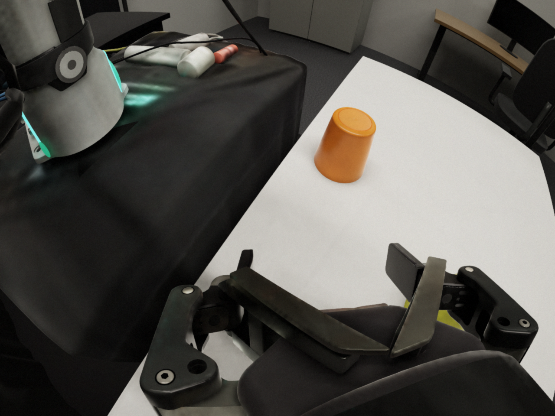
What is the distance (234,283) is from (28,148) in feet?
1.54

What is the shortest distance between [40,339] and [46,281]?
1120mm

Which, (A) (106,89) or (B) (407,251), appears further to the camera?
(A) (106,89)

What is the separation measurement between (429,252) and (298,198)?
0.629 feet

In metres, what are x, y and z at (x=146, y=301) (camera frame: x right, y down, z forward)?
(-0.158, 0.113, 0.277)

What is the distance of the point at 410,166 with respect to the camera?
390 millimetres

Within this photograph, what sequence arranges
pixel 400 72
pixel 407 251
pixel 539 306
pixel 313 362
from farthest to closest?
1. pixel 400 72
2. pixel 539 306
3. pixel 407 251
4. pixel 313 362

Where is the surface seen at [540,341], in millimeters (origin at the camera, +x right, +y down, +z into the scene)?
(423, 215, 231)

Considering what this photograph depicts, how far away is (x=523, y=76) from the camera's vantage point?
87.4 centimetres

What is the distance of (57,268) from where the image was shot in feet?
0.68

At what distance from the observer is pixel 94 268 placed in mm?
216

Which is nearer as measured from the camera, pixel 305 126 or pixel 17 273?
pixel 17 273

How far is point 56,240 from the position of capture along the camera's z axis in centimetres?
22.3

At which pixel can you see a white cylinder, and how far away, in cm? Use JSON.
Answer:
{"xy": [199, 60], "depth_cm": 37.1}

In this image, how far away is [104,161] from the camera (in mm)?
291

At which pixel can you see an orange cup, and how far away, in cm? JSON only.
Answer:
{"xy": [346, 148], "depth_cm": 31.2}

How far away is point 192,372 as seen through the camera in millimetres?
64

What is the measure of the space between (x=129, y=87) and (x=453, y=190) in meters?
0.58

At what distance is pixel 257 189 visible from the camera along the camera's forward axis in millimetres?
485
